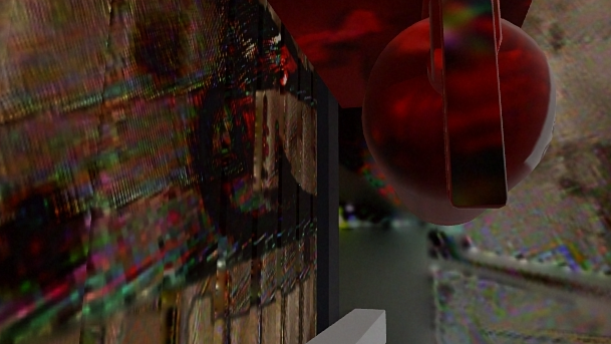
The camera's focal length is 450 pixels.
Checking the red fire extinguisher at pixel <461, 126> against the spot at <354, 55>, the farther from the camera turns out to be the spot at <354, 55>.
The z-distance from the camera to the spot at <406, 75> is 10.2 in.
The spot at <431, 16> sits 7.5 in from the camera.
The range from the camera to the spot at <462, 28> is 6.9 in.
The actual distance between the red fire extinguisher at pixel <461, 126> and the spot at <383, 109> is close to 4.3 in.
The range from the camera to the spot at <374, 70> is 11.5 in.
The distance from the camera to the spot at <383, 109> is 10.8 in.
